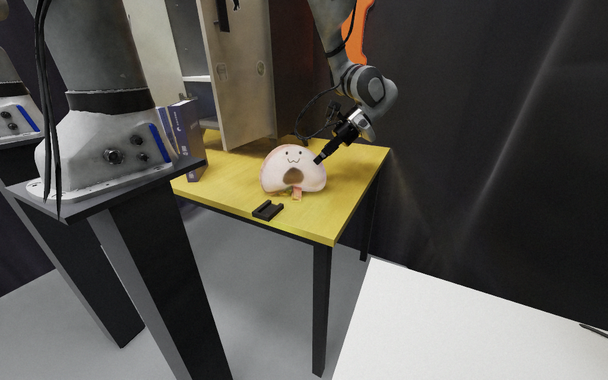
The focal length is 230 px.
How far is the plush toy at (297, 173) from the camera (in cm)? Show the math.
True size: about 21.2 cm
Endpoints: (262, 163), (325, 182)
Apparent size = sqrt((325 - 262)^2 + (182 - 163)^2) = 66 px
Distance from the camera = focal length * true size / apparent size = 230 * 21.2 / 66 = 73.9 cm
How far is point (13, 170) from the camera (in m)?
0.646
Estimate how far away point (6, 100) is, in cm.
60.9
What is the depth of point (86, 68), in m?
0.335
